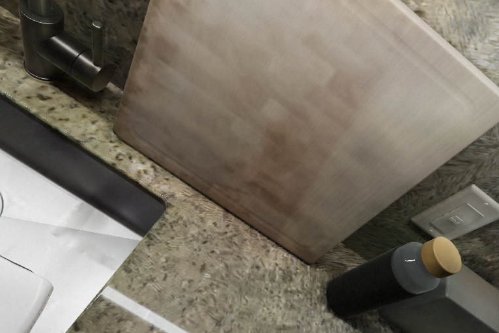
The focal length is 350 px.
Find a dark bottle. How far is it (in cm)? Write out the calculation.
Pixel: (384, 287)
Opposite edges: (369, 260), (390, 304)
Span in pixels = √((390 − 369)² + (304 − 260)²) = 49 px
Physical span ≈ 6.8 cm
Depth = focal length × physical span ÷ span in pixels = 350 × 6.8 ÷ 49 = 48.6 cm
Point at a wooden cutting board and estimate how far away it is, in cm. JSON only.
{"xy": [393, 107], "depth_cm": 38.7}
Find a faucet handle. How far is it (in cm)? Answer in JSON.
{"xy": [88, 70], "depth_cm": 47.4}
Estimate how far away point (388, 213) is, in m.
0.559
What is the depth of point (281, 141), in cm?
45.4
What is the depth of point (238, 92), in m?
0.427
